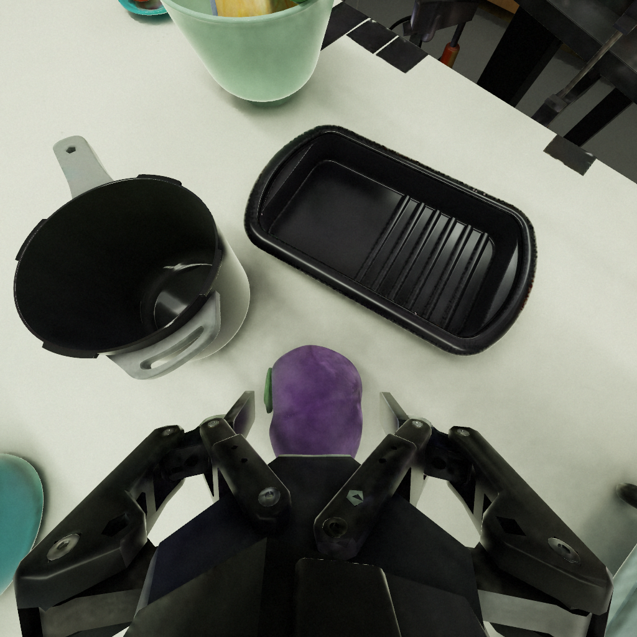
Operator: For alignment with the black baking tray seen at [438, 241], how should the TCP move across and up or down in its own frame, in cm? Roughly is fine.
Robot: 12 centimeters to the right / 13 centimeters up
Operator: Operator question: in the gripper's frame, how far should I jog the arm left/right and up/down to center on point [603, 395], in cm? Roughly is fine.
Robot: 25 centimeters to the right / 1 centimeter down
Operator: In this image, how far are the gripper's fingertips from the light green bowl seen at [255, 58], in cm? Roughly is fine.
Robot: ~29 centimeters
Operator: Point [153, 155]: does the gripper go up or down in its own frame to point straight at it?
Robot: up
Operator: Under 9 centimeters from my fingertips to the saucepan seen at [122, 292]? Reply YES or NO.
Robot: NO
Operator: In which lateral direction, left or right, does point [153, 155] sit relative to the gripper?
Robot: left
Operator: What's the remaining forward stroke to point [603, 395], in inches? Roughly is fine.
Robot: ~1 inch
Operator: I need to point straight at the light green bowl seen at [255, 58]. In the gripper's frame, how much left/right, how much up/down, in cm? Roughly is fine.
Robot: 5 centimeters to the left / 28 centimeters up
